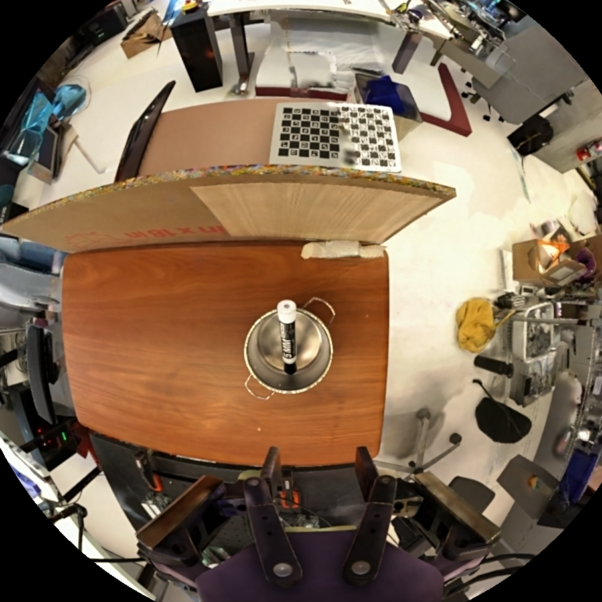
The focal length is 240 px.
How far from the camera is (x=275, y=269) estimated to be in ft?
1.053

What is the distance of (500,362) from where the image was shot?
0.951 metres

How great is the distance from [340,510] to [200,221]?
55.3 cm

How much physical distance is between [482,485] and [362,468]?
1183mm

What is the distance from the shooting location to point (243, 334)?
1.049 ft

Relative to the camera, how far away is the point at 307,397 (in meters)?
0.324

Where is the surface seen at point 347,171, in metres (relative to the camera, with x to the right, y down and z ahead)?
(0.034, -0.095, 0.157)

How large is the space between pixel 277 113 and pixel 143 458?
72.1cm

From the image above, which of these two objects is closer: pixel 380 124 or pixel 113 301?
pixel 113 301

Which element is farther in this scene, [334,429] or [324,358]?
[334,429]

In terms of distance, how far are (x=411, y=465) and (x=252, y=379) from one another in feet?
4.346

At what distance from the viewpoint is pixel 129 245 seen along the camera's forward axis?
0.335 meters

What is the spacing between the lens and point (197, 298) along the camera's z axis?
12.47 inches

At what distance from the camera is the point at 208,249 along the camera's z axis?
317 millimetres

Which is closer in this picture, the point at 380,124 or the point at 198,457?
the point at 198,457

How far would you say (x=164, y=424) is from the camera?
0.315m

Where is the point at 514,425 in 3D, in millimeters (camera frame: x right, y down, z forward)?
(1068, 660, 764)
